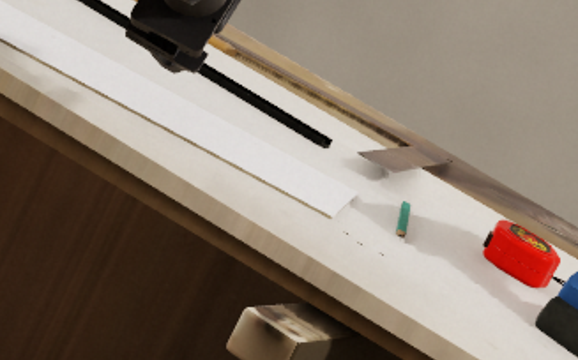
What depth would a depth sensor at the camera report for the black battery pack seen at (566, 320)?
1.85 meters
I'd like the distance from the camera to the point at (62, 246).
2.78 meters
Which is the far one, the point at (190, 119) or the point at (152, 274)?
the point at (152, 274)
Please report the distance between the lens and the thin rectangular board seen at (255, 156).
1.95 meters
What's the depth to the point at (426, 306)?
1.77 meters
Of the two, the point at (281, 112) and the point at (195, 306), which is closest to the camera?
the point at (281, 112)
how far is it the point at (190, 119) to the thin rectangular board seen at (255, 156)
0.07 meters
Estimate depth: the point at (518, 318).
1.87 meters
